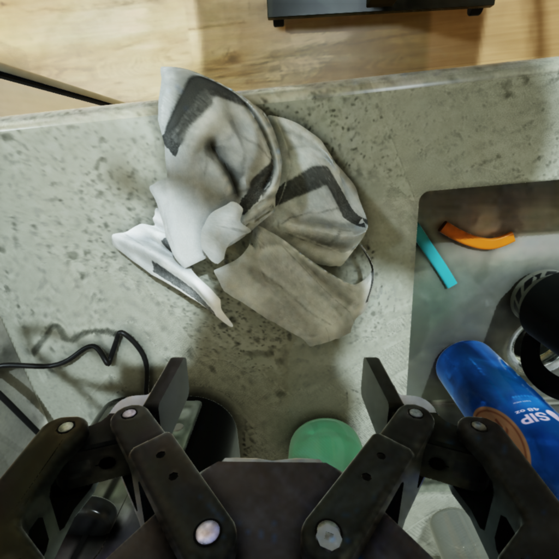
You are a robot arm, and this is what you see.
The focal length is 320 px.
depth at the teal strip at (x=439, y=266): 46.1 cm
the surface at (x=456, y=128) or the black power cord at (x=12, y=364) farther away: the black power cord at (x=12, y=364)
the surface at (x=206, y=232)/the surface at (x=280, y=394) closer to camera: the surface at (x=206, y=232)
the surface at (x=325, y=336) vs the striped cloth at (x=235, y=152) nearer: the striped cloth at (x=235, y=152)
which farther the surface at (x=326, y=297) or the orange curved strip at (x=500, y=240): the orange curved strip at (x=500, y=240)
depth of the surface at (x=384, y=344): 34.0 cm
